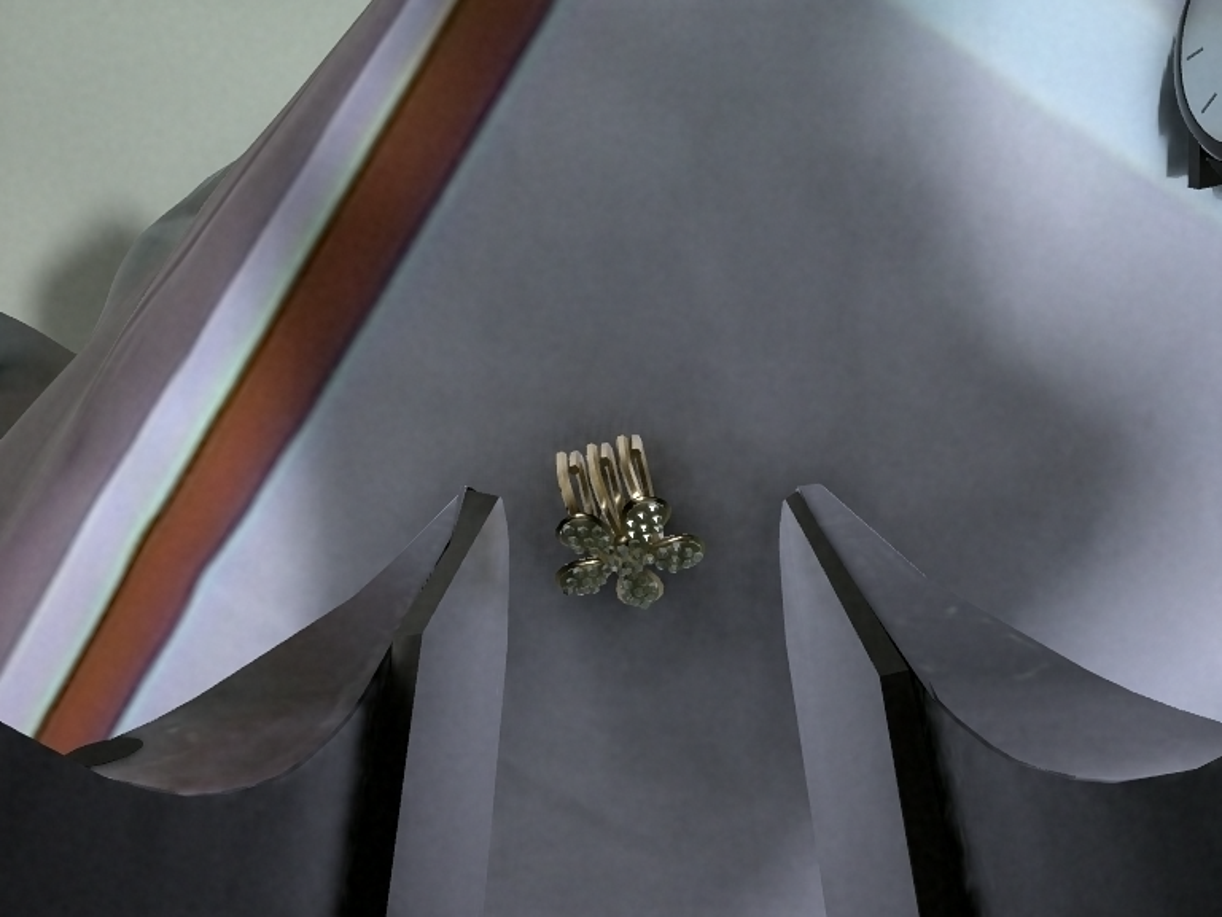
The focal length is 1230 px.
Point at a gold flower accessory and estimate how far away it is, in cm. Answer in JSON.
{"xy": [621, 532], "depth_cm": 15.4}
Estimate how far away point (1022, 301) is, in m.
0.154
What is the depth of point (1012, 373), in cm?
15.8
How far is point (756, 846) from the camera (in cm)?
19.0
